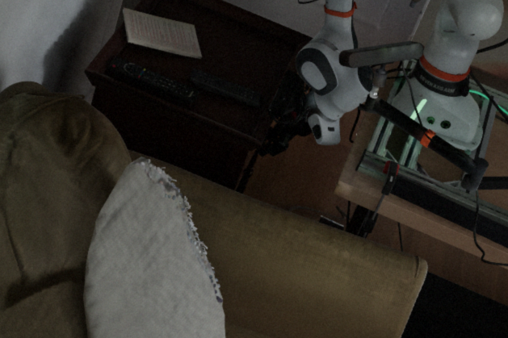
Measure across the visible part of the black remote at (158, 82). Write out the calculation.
Real span ≈ 21.2 cm
Edge pixels: (110, 62), (196, 99)
Apparent span = √((196 - 110)² + (99 - 62)²) = 94 px
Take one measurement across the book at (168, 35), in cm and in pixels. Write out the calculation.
Real span ≈ 18.9 cm
Edge pixels: (125, 24), (198, 43)
Apparent span = √((198 - 125)² + (43 - 24)²) = 75 px
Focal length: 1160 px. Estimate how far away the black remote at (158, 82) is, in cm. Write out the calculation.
Distance = focal length · real span / apparent span = 1160 · 21.2 / 94 = 261.6 cm
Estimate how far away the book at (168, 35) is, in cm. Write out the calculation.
Distance = focal length · real span / apparent span = 1160 · 18.9 / 75 = 292.3 cm
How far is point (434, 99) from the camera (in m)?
2.61
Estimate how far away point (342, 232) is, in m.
2.37
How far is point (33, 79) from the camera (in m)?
2.61
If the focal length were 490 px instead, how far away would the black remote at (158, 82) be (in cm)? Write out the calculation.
Distance = focal length · real span / apparent span = 490 · 21.2 / 94 = 110.5 cm
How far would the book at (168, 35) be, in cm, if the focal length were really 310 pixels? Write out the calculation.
Distance = focal length · real span / apparent span = 310 · 18.9 / 75 = 78.1 cm
